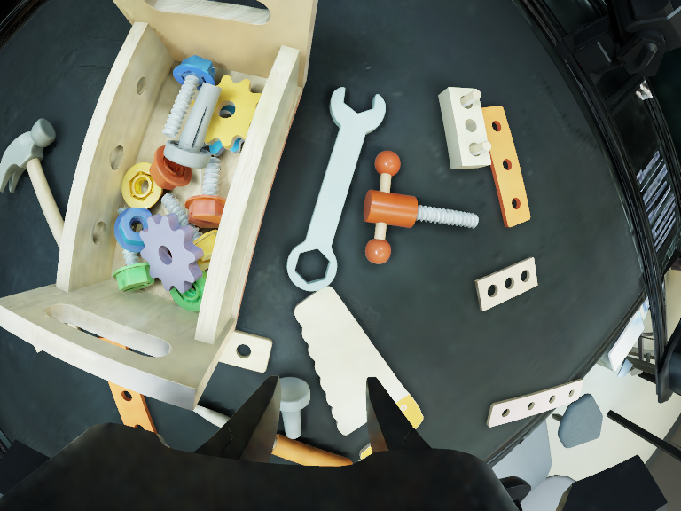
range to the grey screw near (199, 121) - 18.5 cm
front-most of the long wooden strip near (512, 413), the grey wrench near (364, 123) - the grey wrench
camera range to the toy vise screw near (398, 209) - 23.2 cm
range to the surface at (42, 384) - 22.0 cm
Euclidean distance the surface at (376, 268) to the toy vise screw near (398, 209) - 5.3 cm
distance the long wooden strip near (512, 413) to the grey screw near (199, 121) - 39.7 cm
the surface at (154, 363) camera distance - 12.8 cm
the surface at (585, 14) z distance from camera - 27.6 cm
